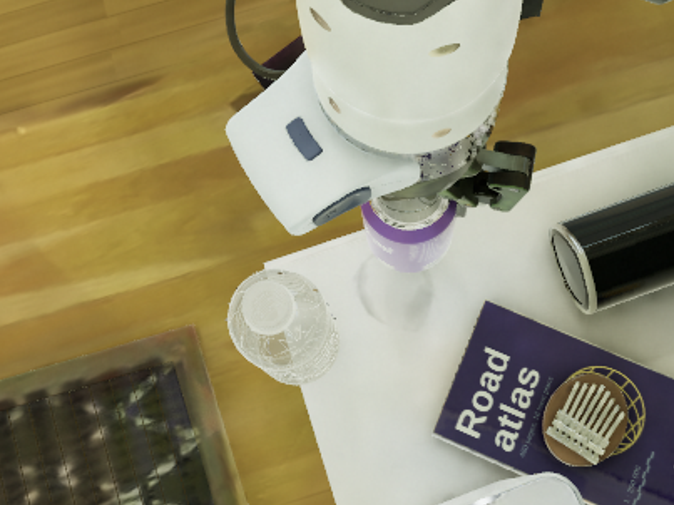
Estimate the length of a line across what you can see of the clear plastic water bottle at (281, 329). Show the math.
True span ≈ 6.1 cm
Edge pixels: (250, 361), (320, 291)
Span in pixels = sqrt((320 - 250)^2 + (361 - 291)^2) = 99 px
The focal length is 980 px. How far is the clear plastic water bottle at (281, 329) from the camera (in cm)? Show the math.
Depth = focal length * true span / span in pixels = 980 * 6.1 / 99 = 60.4 cm
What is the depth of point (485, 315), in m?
0.73
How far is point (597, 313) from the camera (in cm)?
75.9
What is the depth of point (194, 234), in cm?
147.2
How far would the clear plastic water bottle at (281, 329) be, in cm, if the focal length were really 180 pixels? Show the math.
Depth = focal length * true span / span in pixels = 180 * 6.1 / 99 = 11.1 cm
